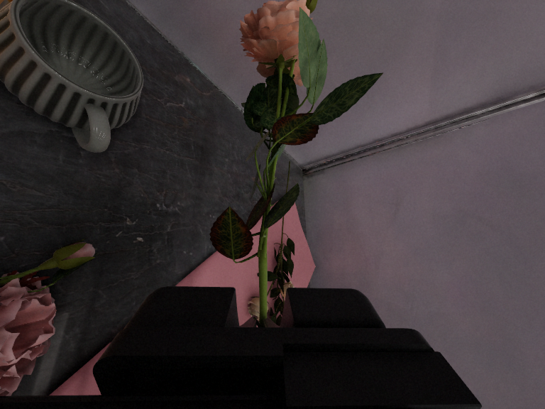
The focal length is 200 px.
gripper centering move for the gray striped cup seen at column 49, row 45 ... left 220 millimeters, up 216 millimeters
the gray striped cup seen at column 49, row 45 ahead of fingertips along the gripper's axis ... 152 millimeters
